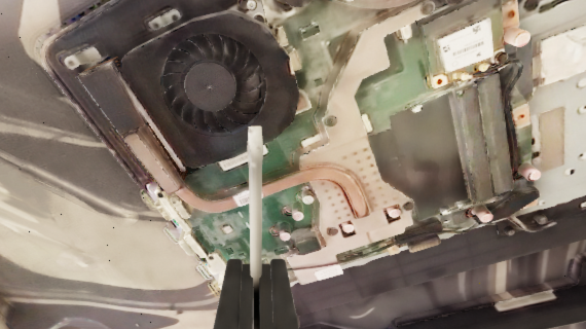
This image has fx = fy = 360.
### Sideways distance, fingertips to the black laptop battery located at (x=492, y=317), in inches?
Right 6 in

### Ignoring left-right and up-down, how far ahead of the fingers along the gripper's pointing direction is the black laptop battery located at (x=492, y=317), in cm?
~10 cm

